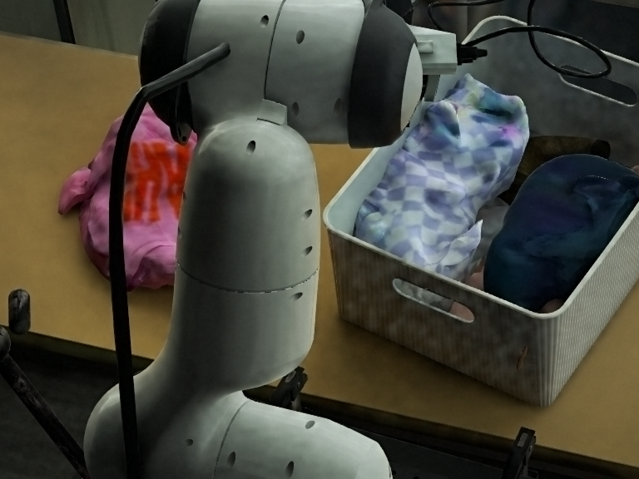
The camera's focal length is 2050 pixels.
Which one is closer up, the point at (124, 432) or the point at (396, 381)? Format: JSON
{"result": "point at (124, 432)"}

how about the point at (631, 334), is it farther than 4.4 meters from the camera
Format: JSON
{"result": false}

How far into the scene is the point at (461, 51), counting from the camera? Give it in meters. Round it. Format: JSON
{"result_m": 2.0}

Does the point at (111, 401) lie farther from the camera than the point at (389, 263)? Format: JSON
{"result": false}

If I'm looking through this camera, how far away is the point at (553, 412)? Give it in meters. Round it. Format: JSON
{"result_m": 2.2}

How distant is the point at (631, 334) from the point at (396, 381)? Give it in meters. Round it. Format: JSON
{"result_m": 0.3}

